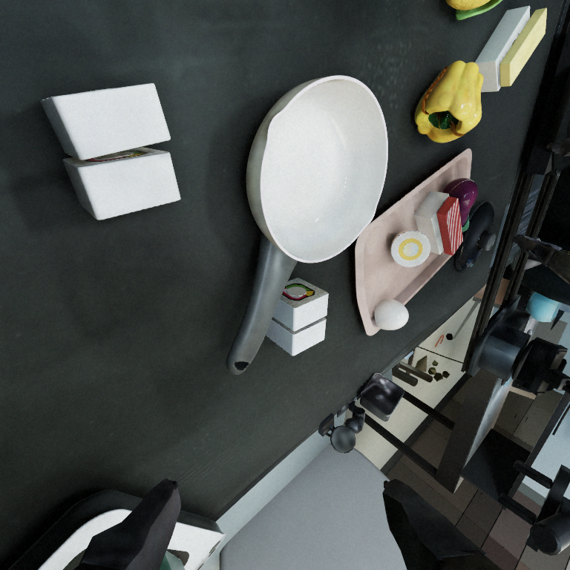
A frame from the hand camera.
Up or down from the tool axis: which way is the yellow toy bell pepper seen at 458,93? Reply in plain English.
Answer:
The gripper should go up.
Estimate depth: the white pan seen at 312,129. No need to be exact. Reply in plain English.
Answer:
Maybe 22 centimeters.
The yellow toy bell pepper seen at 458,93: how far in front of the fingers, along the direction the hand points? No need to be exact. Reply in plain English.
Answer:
Around 24 centimeters forward.
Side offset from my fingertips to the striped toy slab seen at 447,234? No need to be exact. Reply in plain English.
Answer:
Something like 19 centimeters to the right.
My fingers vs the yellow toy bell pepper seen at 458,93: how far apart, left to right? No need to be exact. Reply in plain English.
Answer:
That's 15 centimeters to the right.
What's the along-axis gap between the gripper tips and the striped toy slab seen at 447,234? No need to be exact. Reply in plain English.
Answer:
The striped toy slab seen at 447,234: 28 centimeters.
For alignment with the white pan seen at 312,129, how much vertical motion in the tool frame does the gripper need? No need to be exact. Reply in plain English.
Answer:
A correction of 11 centimeters up.
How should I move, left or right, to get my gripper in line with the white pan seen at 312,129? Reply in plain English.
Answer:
Right, that's it.
